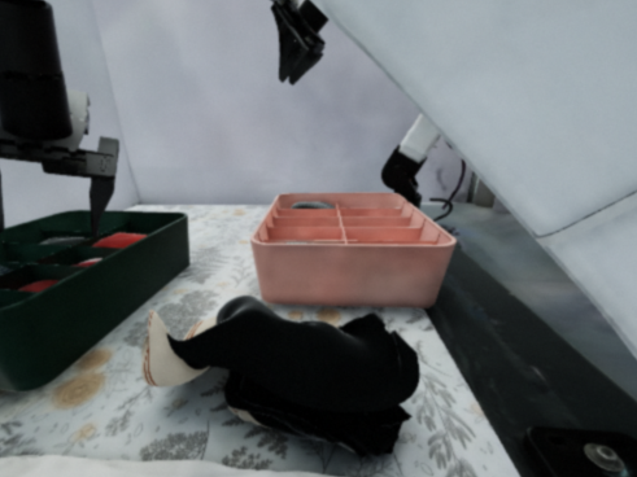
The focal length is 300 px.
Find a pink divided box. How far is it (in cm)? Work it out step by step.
Pixel: (395, 254)
Edge pixels: (251, 245), (452, 251)
Size in the image = sqrt((452 - 251)^2 + (251 - 245)^2) = 201 px
Real size ≈ 22.2 cm
Depth = focal length * real size / size in the image = 300 * 22.2 / 201 = 33.1 cm
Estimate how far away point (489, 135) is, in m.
0.088
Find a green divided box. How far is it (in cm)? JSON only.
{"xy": [56, 319], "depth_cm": 26.3}
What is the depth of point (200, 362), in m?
0.209
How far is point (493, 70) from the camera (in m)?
0.082
